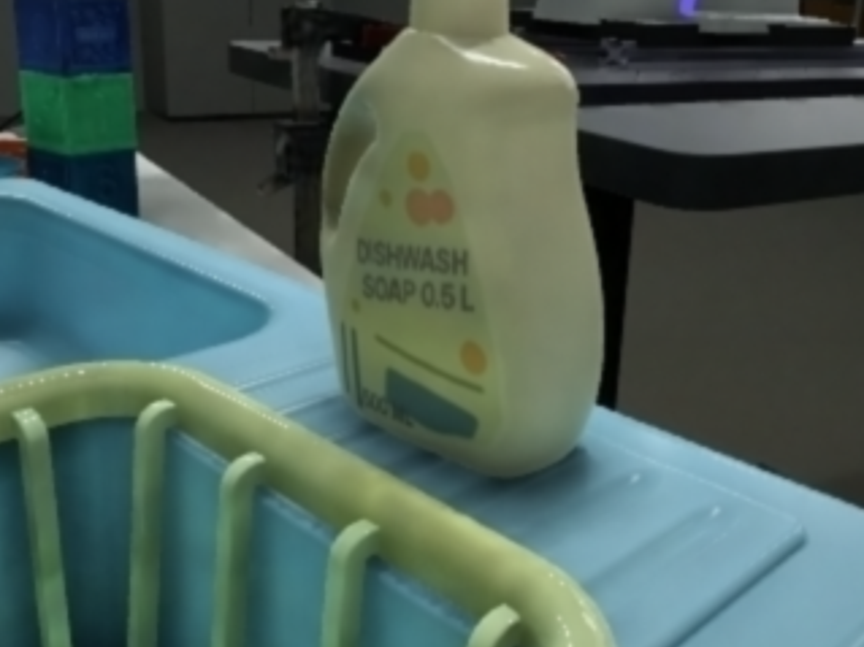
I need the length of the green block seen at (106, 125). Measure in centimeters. Looks like 7.5 centimeters.
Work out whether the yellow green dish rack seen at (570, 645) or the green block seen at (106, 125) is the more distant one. Looks like the green block.
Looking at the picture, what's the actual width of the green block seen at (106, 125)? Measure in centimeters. Approximately 5.3 centimeters.
